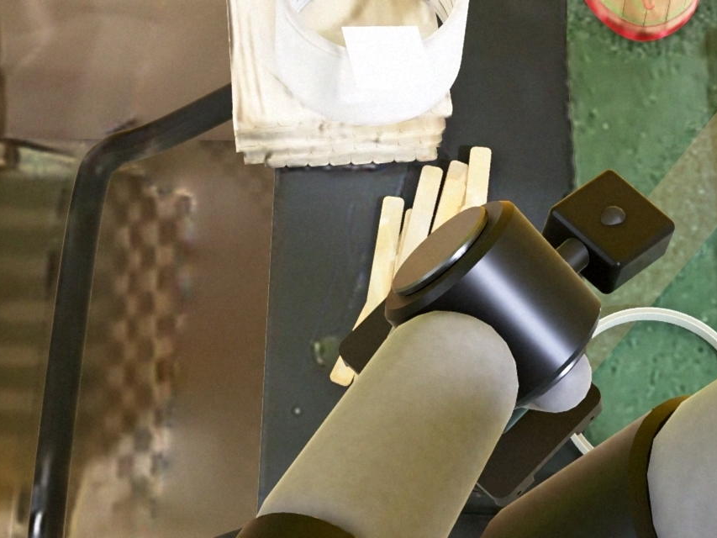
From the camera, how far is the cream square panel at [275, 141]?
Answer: 1.52 meters.
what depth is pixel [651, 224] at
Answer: 1.26 meters.
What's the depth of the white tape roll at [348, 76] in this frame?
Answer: 1.48 meters.
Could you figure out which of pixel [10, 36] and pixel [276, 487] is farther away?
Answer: Pixel [10, 36].
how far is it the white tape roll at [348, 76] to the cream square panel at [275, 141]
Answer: 0.07 meters.
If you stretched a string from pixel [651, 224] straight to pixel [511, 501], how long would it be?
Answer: 0.13 meters.
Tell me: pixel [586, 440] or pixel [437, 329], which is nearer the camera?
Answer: Pixel [437, 329].
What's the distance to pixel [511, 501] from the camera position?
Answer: 1.24 meters.
